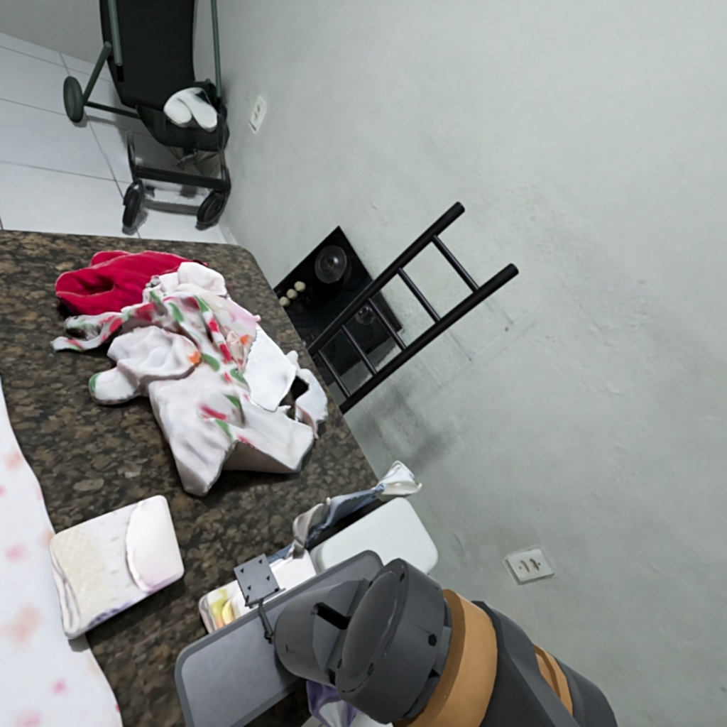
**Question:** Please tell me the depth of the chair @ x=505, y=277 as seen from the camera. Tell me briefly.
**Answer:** Estimated at 73.2 cm.

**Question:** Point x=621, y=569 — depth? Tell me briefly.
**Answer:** Approximately 96.6 cm.

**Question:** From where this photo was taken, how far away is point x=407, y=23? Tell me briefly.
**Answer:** Approximately 115.9 cm.

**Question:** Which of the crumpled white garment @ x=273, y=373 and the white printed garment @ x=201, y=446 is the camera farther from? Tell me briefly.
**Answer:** the crumpled white garment

